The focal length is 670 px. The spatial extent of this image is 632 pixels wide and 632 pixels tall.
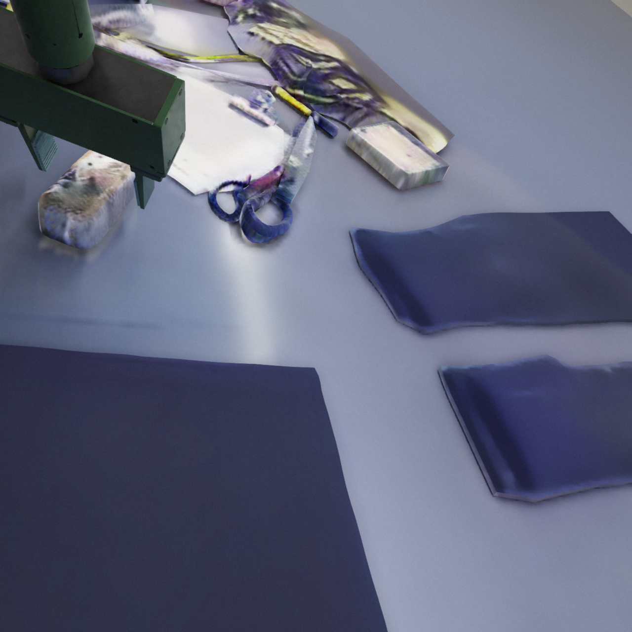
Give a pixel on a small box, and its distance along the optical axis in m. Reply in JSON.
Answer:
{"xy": [421, 163], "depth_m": 0.852}

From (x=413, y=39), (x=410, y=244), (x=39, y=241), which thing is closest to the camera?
(x=39, y=241)

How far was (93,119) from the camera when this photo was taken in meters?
0.472

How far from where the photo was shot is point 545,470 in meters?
0.566

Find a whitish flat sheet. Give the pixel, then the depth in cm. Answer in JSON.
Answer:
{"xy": [168, 20], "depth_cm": 98.3}

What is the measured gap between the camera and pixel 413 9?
4.623 feet

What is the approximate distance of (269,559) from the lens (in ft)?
1.428

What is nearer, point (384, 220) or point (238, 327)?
point (238, 327)

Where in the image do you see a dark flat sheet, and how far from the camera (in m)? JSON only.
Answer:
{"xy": [526, 265], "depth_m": 0.797}

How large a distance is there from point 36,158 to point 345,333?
12.26 inches

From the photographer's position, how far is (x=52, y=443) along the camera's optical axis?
0.446m

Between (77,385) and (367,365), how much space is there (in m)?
0.245

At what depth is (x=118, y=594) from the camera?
39.1 cm

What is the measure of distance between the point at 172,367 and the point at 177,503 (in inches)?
4.61

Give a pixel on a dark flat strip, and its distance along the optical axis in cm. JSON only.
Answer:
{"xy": [567, 411], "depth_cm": 63.0}

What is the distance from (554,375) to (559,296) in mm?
142

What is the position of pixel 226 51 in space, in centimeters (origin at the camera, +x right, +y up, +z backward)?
(-12.8, 38.1, -97.0)

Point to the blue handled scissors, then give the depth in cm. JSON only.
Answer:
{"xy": [252, 229], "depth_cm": 65.4}

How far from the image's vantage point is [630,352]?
74.4 cm

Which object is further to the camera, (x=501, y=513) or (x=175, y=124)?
(x=501, y=513)

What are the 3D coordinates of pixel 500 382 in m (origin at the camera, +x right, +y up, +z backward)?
(0.172, -0.062, -0.629)

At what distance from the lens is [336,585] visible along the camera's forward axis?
1.433 ft
